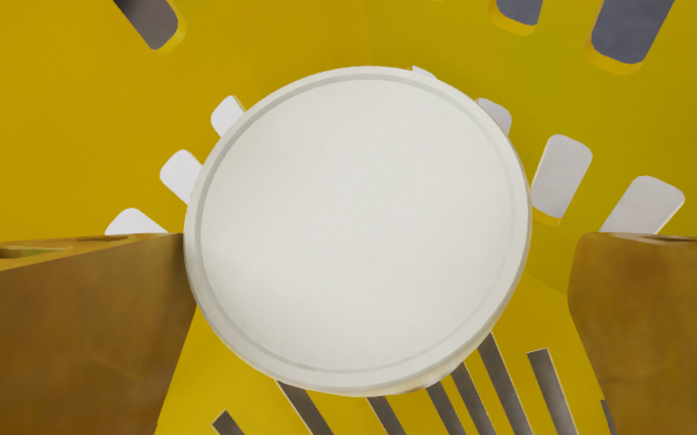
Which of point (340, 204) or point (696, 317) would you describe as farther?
point (340, 204)

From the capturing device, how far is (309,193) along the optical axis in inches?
2.92

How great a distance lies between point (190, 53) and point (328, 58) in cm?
3.0

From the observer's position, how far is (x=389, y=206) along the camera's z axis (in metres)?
0.071

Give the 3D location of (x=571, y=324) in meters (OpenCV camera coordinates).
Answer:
(0.056, 0.027, 0.115)

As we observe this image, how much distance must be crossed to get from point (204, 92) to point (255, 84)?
0.50 inches

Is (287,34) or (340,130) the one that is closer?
(340,130)

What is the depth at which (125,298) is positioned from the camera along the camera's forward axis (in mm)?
59

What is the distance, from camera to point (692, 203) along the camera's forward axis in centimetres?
7.5

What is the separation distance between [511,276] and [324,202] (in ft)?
0.098

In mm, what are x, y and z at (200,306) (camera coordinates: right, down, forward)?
(-22, 13, 70)

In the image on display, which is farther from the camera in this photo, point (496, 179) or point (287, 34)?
point (287, 34)

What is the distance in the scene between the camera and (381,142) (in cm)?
7.6

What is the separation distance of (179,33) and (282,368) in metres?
0.064

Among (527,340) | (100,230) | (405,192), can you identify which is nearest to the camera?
(405,192)

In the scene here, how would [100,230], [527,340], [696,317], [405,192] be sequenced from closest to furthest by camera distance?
[696,317], [405,192], [100,230], [527,340]

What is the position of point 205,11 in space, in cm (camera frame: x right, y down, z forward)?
(-2.7, -3.8, 8.8)

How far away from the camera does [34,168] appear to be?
0.078m

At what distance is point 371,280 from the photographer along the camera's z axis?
0.220 ft

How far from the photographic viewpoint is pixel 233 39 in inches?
3.73

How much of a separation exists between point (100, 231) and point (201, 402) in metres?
0.057

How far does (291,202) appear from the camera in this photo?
74 mm

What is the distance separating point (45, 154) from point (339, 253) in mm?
52
